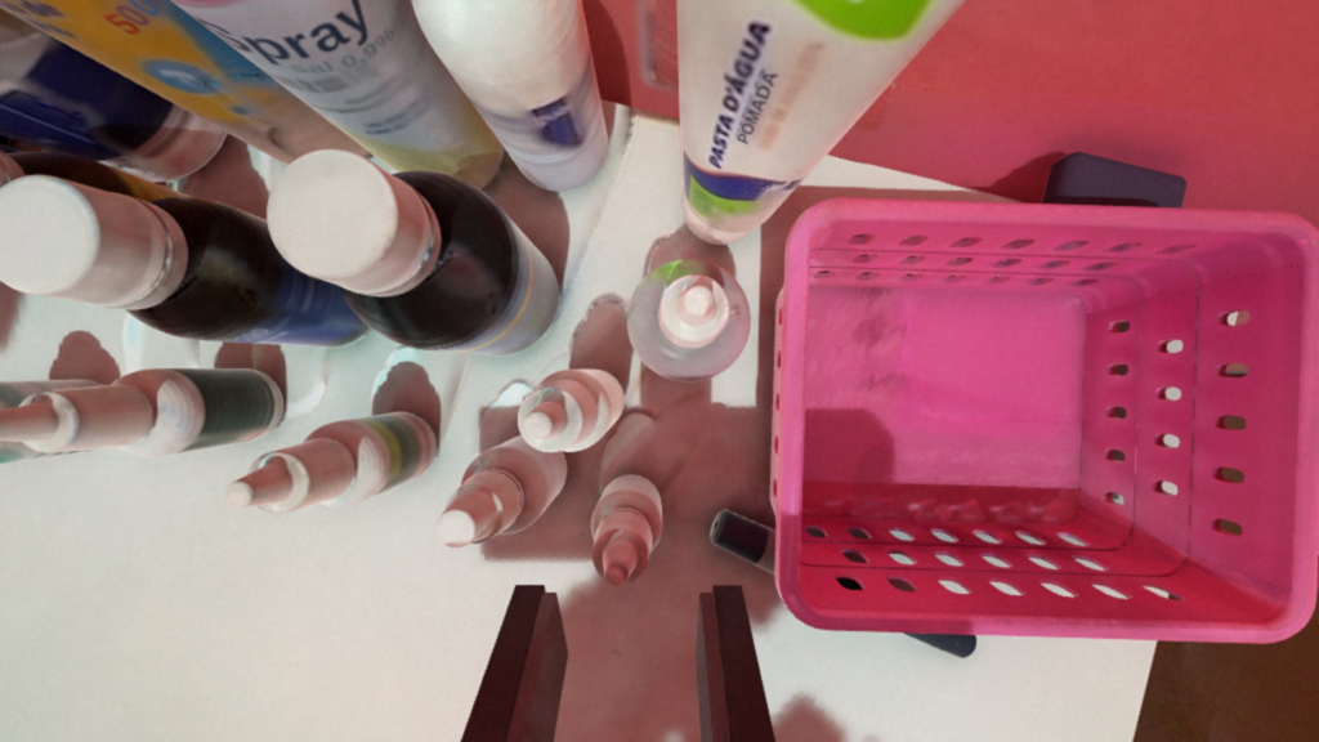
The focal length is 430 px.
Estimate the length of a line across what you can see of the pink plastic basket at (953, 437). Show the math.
Physical span ≈ 12.3 cm
Opposite edges: (1040, 636), (1053, 203)
Span in the image = sqrt((1053 - 1040)^2 + (636 - 203)^2) = 433 px
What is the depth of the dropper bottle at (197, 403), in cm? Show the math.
Physical span ≈ 2.9 cm
Opposite edges: (194, 368), (202, 448)
Span in the image = sqrt((202 - 194)^2 + (448 - 368)^2) = 80 px
Depth = focal length * physical span / span in the image = 430 * 2.9 / 80 = 15.6 cm
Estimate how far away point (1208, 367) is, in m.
0.145
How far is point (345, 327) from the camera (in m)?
0.169
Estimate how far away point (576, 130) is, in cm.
14.4
